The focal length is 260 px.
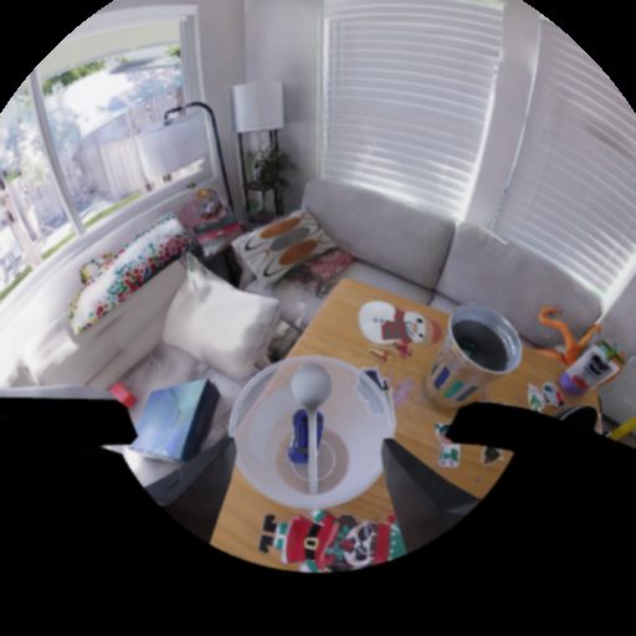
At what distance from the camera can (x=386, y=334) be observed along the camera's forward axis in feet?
1.308

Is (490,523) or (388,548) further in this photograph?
(388,548)

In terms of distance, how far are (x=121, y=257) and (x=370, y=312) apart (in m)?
1.097

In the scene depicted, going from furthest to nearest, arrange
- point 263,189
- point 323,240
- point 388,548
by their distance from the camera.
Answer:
1. point 263,189
2. point 323,240
3. point 388,548

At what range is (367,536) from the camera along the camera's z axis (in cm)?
21.0

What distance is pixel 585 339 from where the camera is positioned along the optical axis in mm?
733

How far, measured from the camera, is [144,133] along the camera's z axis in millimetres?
733

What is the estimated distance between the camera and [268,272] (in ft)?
3.895

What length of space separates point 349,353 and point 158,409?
754 mm

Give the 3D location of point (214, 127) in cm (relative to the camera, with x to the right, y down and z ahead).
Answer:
(-54.8, -100.7, 104.1)

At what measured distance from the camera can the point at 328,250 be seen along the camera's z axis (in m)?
1.379

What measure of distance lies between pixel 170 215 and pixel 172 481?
1324 millimetres

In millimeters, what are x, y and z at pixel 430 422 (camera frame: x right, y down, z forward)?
(147, 137, 300)

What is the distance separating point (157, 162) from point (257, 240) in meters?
0.621

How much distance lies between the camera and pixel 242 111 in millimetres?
1176

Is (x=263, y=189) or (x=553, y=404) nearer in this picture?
(x=553, y=404)

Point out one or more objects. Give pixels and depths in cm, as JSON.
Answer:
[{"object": "patterned cushion", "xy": [263, 258], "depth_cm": 117.7}, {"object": "shelf lamp", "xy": [247, 101], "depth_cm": 111.1}, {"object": "red patterned cloth", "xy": [321, 273], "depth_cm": 125.5}, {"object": "arc lamp", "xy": [179, 136], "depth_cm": 80.3}, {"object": "metallic cup", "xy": [450, 369], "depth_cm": 25.9}, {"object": "flowered pillow", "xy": [112, 286], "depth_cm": 86.1}]

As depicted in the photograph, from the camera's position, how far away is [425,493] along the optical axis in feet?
0.216
